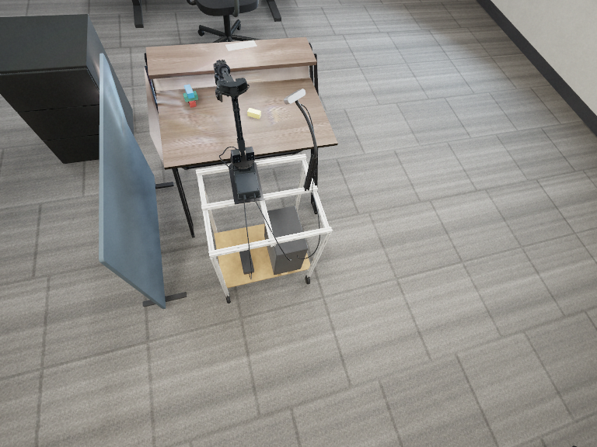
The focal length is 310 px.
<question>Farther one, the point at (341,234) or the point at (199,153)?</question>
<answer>the point at (341,234)</answer>
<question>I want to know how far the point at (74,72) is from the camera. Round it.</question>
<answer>1.6m</answer>
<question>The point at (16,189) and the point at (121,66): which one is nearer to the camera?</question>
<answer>the point at (16,189)</answer>
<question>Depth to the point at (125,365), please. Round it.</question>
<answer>1.6m</answer>
